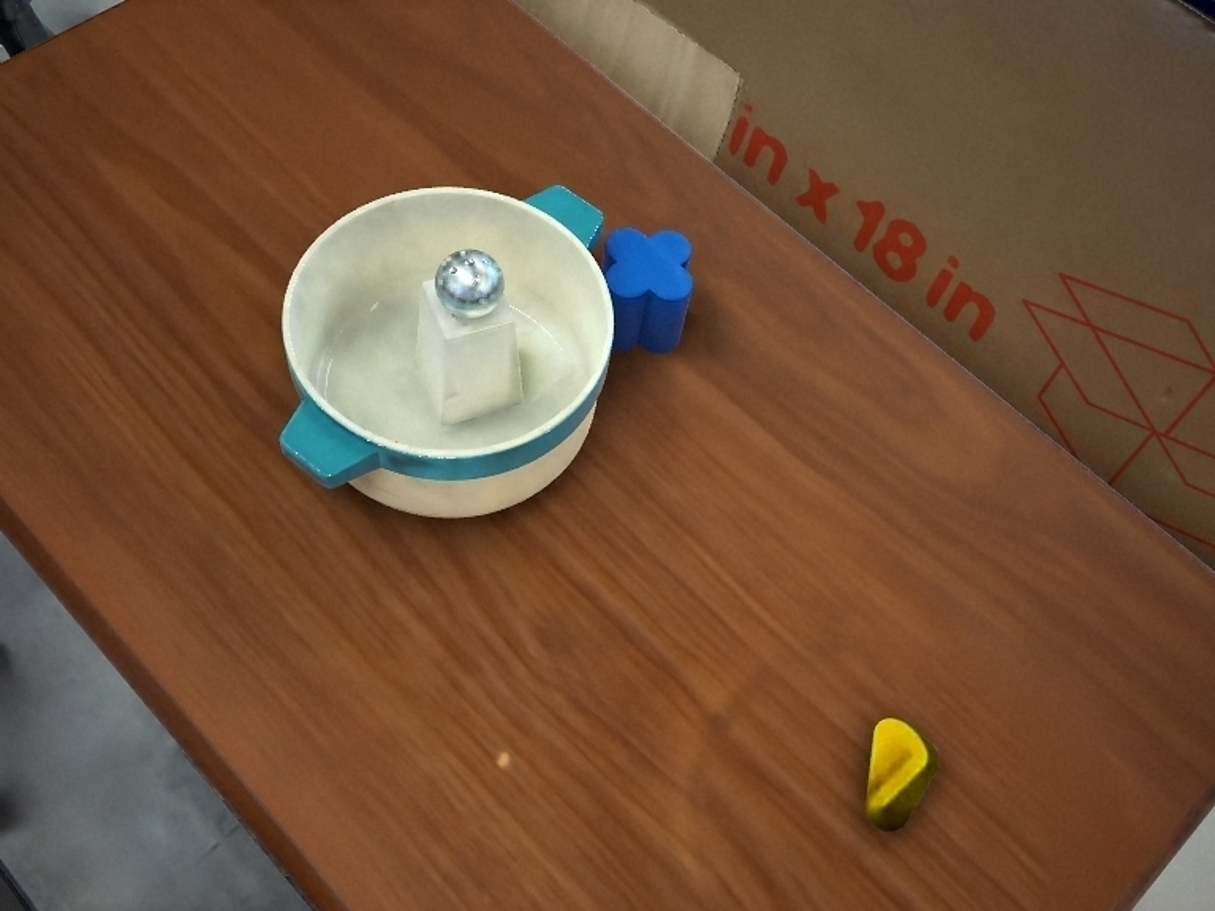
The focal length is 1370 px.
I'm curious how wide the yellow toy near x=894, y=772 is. 2.3 cm
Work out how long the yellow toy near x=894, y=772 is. 3.9 cm
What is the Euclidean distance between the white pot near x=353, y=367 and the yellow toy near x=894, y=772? 26.9 cm
